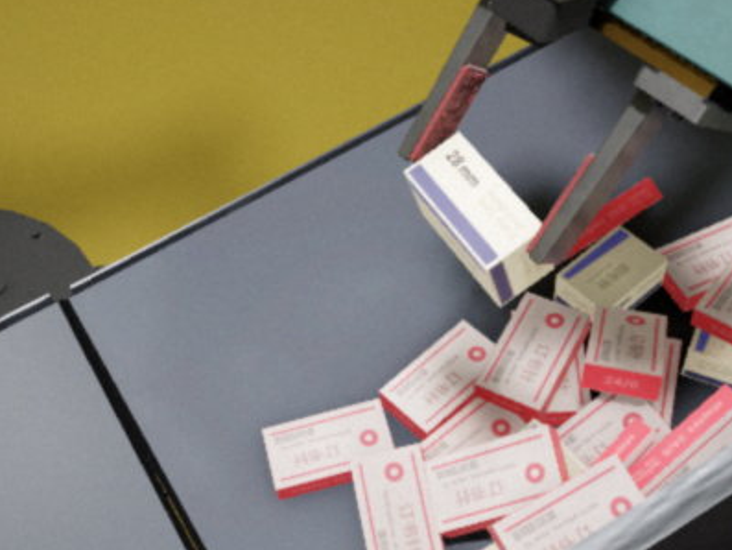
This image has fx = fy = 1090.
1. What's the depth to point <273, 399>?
0.634 m
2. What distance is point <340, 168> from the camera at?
0.738 m
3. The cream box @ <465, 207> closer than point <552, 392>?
yes
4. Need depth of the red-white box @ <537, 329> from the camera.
0.613 m
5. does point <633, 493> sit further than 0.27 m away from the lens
yes
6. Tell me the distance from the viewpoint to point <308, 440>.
0.599 m
